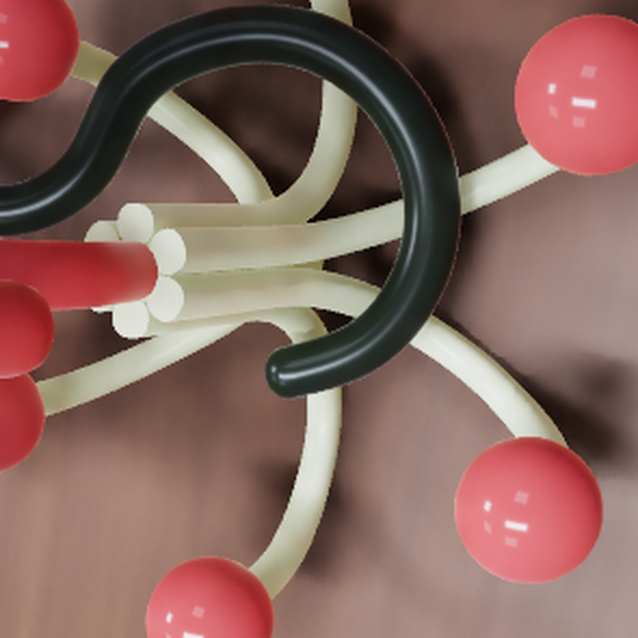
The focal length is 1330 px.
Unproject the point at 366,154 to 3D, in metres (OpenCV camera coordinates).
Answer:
(0.008, -0.027, 0.220)

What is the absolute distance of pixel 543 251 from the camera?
20.7 cm

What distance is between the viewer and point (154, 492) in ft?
0.81

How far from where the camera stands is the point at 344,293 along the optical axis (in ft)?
0.67

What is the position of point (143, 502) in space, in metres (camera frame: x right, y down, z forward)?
(-0.033, 0.035, 0.249)

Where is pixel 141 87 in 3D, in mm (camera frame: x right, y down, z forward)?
(-27, -35, 201)

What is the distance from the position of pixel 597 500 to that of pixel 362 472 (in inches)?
2.43

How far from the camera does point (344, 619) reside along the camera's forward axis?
0.23 meters

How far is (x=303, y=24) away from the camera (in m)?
0.20

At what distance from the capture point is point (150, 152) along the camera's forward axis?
0.792ft

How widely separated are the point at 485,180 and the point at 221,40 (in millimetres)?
45

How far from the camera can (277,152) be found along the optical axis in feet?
0.75

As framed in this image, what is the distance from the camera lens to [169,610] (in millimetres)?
193

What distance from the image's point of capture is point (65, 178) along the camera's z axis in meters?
0.20
